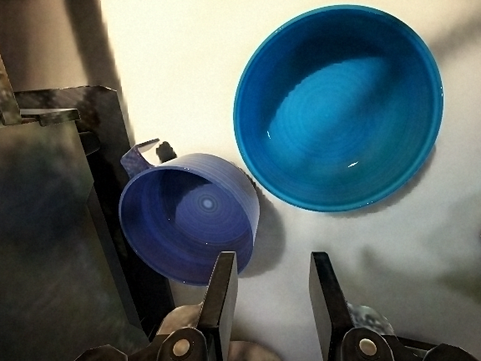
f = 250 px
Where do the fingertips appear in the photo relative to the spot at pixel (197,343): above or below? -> above
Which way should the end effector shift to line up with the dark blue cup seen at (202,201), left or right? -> left
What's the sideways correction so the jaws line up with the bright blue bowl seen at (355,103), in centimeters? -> right 5.9cm
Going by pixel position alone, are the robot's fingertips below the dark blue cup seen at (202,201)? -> yes
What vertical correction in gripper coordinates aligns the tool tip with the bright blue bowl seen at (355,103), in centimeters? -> up 6.7cm
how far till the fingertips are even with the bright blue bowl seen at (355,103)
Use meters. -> 0.089m
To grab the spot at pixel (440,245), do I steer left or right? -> right
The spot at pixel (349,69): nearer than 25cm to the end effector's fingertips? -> yes
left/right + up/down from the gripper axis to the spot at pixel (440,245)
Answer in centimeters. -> right 14.4cm, then down 4.8cm
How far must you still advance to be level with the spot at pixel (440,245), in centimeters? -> 8.7cm
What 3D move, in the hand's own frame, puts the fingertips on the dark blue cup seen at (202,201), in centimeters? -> left 6.3cm, then down 2.1cm, then forward 11.7cm
